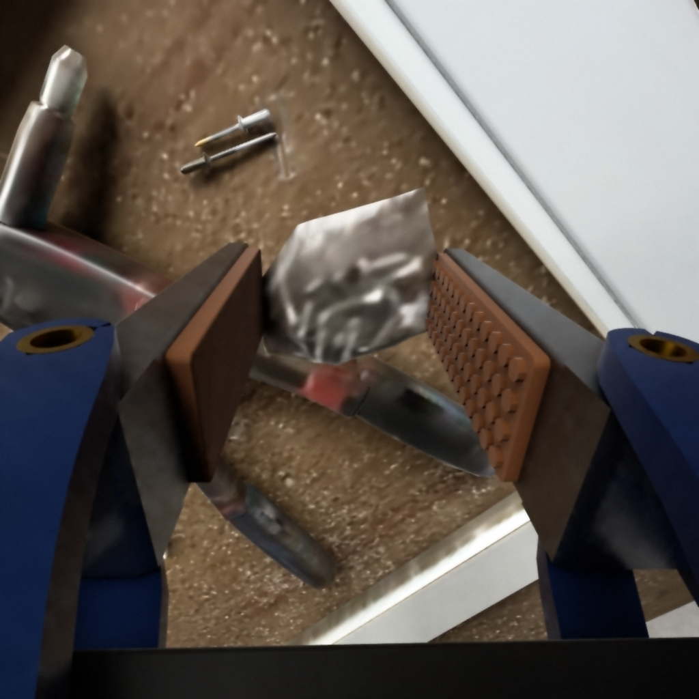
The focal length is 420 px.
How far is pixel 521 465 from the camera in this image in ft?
0.19

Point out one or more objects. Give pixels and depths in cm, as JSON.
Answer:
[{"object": "silver rivet", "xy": [196, 166], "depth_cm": 15.7}]

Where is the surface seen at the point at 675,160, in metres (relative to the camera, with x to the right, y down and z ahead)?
(0.114, -0.066, 0.146)

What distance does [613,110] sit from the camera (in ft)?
0.45

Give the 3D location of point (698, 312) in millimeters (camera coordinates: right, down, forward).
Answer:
(145, -15, 173)

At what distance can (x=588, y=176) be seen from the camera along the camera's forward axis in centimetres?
14.7

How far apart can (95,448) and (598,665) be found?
32 mm

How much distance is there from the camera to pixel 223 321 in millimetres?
62

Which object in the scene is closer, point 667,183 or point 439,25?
point 439,25

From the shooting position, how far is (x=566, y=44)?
0.426ft

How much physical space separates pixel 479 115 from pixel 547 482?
0.13 meters

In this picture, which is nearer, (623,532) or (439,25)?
(623,532)

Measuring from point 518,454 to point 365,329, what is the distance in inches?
2.03

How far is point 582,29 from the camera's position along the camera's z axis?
0.421 feet

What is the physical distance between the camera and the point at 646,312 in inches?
6.77

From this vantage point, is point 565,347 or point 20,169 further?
point 20,169

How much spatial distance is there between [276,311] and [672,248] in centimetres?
15.7

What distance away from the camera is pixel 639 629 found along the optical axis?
1.71 inches
